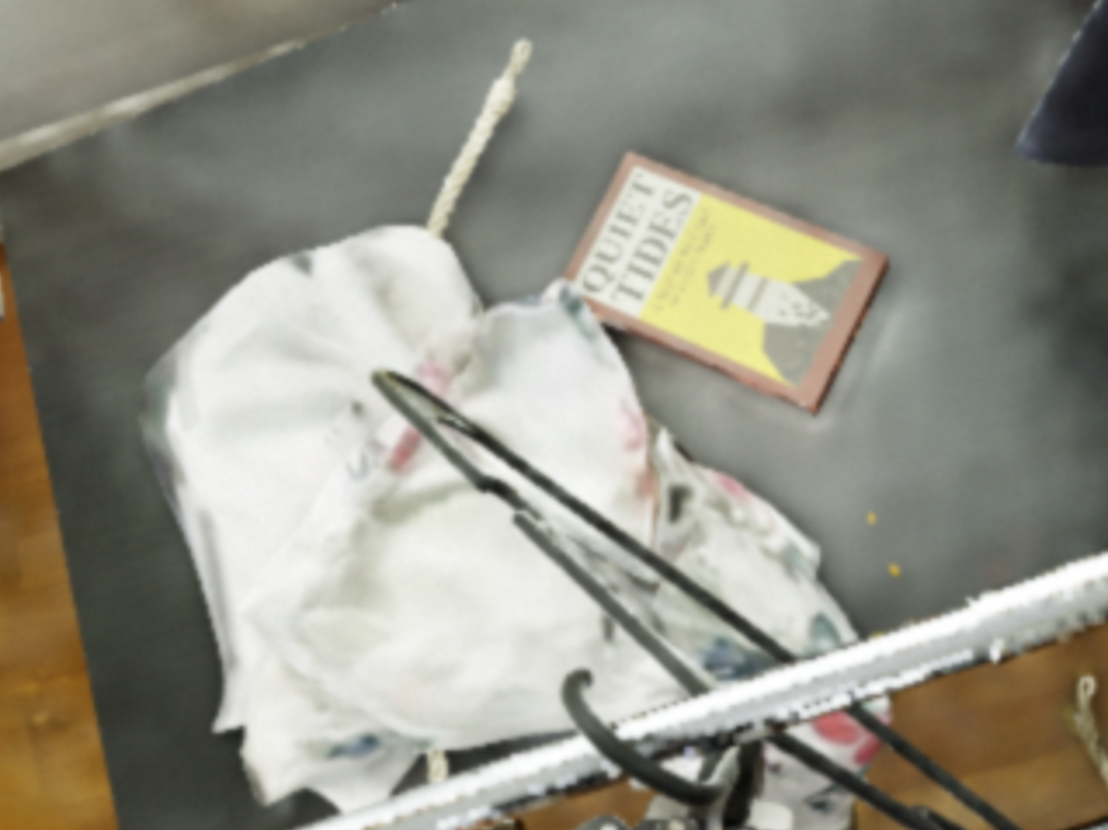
nearer the camera, the black hanger at (418, 415) or the yellow book at (734, 279) = black hanger
the yellow book at (734, 279) width (m) = 0.11
the black hanger at (418, 415) ↔ the yellow book at (734, 279) distance (m) = 0.32
